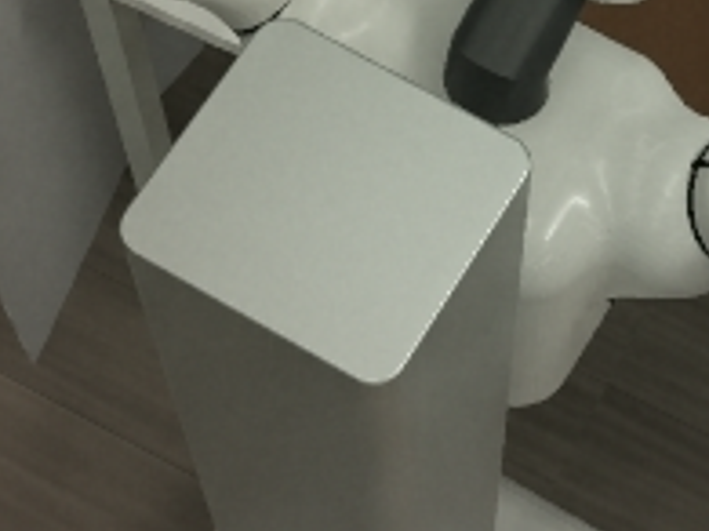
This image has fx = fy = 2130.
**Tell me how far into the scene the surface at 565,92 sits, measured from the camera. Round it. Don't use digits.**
One hundred thirty-two centimetres.

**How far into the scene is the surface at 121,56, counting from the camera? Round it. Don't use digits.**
Two hundred thirty centimetres.

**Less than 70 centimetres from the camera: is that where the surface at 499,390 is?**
No.

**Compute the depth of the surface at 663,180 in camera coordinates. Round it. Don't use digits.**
One hundred twenty-nine centimetres.

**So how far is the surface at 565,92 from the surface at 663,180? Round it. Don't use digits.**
Nine centimetres.

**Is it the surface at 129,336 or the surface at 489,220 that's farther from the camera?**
The surface at 129,336.

